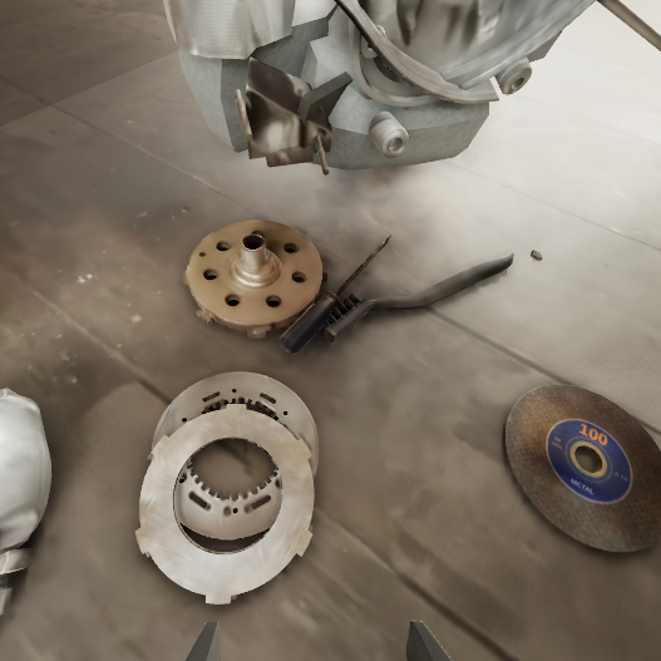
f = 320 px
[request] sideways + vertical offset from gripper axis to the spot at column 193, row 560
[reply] left by 57mm / down by 46mm
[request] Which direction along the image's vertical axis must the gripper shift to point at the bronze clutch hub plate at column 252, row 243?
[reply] up
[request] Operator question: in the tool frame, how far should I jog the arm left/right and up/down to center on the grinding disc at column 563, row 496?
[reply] right by 153mm / down by 32mm
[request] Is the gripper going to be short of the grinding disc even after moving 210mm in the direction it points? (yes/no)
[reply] no
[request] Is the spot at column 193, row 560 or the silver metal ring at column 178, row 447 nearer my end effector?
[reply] the spot at column 193, row 560
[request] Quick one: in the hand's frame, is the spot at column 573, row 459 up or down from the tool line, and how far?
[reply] down by 17mm
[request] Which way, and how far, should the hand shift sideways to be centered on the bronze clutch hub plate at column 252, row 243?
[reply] left by 35mm
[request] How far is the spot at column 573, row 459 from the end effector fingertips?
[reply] about 199mm
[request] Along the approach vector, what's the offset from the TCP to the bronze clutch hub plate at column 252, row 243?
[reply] about 187mm
